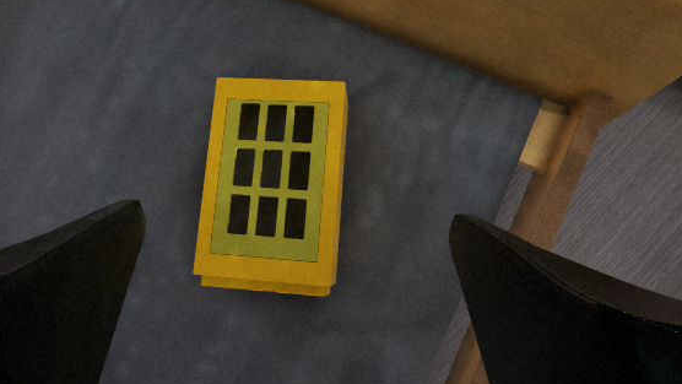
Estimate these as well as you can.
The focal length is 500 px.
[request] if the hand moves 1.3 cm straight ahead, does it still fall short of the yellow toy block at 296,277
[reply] Yep
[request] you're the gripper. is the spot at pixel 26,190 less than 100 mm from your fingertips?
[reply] Nope
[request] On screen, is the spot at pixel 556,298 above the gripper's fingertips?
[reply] Nope.
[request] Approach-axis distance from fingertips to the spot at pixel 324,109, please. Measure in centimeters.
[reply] The along-axis distance from the fingertips to the spot at pixel 324,109 works out to 9.0 cm.
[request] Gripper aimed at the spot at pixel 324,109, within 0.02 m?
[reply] Nope
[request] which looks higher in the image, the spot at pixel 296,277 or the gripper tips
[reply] In the image, the gripper tips appear higher than the spot at pixel 296,277.
